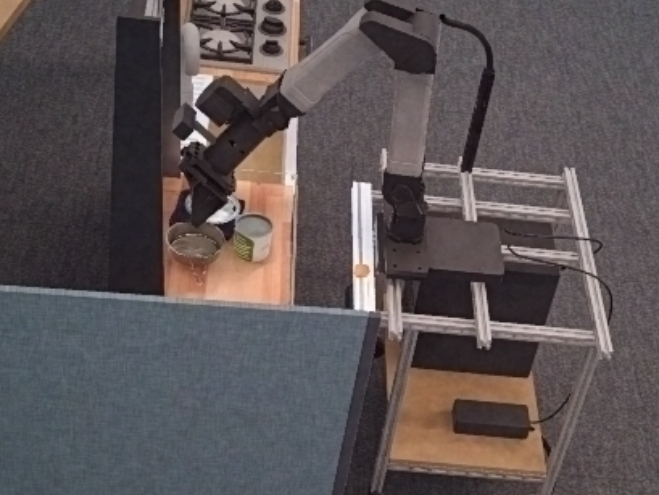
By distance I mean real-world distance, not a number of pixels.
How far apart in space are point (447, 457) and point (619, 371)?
0.634m

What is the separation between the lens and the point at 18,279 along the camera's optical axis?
9.907ft

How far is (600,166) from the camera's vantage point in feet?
11.802

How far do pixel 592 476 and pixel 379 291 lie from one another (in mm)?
551

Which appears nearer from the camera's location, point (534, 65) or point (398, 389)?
point (398, 389)

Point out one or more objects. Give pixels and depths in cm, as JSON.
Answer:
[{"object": "silver container", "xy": [190, 253], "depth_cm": 235.3}]

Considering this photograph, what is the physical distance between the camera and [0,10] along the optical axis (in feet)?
8.145

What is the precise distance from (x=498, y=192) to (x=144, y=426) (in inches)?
58.06

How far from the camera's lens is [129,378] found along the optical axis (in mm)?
2154

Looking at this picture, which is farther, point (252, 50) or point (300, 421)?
point (252, 50)

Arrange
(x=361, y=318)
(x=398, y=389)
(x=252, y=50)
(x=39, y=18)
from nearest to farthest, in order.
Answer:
(x=361, y=318), (x=398, y=389), (x=252, y=50), (x=39, y=18)

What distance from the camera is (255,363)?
2.141 metres

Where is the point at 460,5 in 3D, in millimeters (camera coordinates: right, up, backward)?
(373, 690, -4112)

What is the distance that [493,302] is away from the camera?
8.563 feet

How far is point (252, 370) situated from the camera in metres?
2.151

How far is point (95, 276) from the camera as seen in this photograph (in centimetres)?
305.8

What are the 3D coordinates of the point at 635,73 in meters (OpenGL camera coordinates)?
(0.841, 0.478, -3.954)

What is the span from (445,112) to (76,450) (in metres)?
1.728
